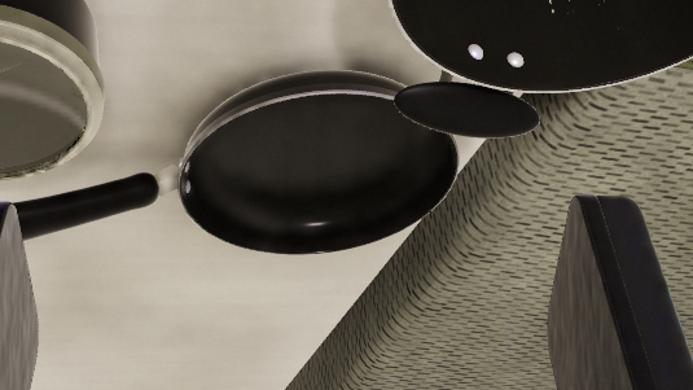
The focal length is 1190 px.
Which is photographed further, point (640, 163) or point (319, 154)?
point (640, 163)

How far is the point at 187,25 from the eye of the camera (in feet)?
2.49

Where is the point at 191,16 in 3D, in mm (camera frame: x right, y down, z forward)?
(-99, -113, 751)

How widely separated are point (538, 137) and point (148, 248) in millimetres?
340

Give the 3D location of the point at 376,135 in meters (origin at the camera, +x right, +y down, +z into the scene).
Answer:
(0.022, -0.044, 0.877)

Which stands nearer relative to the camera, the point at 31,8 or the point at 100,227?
the point at 31,8

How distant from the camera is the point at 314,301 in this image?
108.3 centimetres

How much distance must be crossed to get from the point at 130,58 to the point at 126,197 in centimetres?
10.5

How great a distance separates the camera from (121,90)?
2.633 feet

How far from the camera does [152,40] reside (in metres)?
0.77

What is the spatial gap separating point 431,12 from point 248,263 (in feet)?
1.31

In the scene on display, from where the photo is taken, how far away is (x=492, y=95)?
27.68 inches

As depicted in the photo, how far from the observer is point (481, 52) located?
2.241 ft

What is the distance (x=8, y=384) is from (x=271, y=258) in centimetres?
89.6

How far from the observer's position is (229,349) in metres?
1.14

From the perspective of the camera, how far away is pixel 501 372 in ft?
4.44

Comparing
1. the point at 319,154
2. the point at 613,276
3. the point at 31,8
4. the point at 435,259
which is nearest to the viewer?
the point at 613,276
